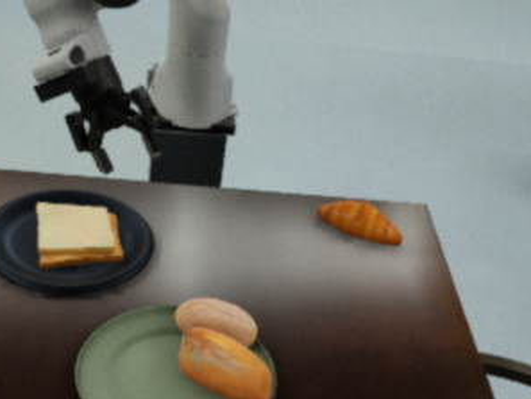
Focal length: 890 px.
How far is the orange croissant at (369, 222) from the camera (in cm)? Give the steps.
Physical size ~ 14.4 cm
Opposite edges: (320, 206), (400, 233)
Size in the image = sqrt((400 - 320)**2 + (233 - 206)**2) = 84 px
Distance from the camera = focal length * physical size / size in the image = 890 * 14.4 / 84 = 152.6 cm
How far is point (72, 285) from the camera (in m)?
1.283
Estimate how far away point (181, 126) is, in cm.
167.6
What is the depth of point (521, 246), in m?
2.911
